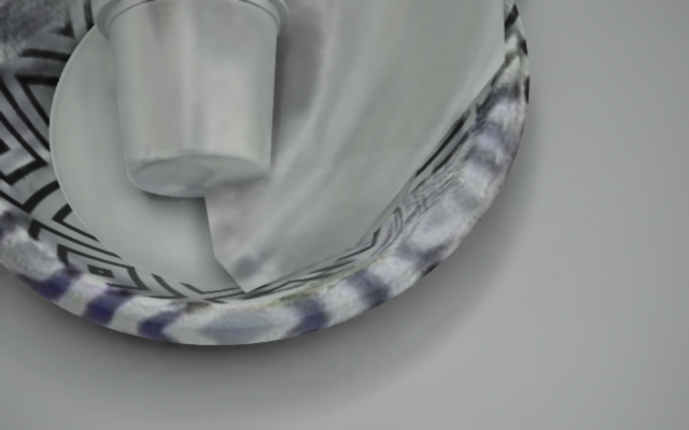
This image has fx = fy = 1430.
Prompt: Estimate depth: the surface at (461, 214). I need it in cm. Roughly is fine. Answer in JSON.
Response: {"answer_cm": 34}

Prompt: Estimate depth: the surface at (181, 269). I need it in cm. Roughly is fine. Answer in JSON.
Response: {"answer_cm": 37}

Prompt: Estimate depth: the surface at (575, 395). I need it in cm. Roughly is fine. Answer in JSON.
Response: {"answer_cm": 36}

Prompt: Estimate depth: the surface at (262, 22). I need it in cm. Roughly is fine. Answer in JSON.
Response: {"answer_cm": 37}

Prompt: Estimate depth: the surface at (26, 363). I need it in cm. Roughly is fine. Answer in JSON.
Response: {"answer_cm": 37}

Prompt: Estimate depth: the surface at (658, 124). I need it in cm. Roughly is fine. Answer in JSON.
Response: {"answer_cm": 39}

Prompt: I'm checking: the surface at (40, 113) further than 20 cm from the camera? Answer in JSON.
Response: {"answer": true}

